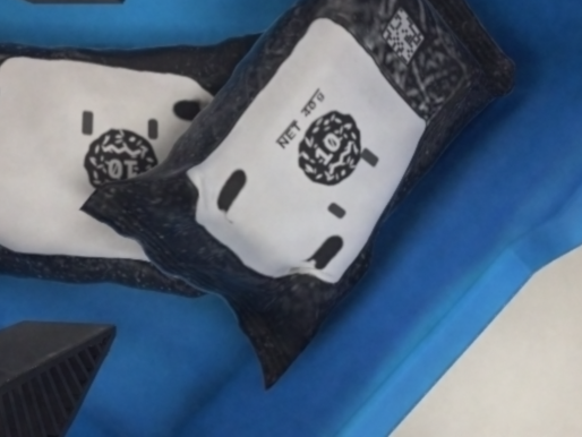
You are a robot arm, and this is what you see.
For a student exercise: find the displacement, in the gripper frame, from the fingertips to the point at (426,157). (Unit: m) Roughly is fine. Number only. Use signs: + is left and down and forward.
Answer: -0.09, 0.00, 0.03
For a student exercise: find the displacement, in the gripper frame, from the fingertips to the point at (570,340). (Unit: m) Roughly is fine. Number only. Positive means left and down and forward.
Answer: -0.15, 0.07, 0.08
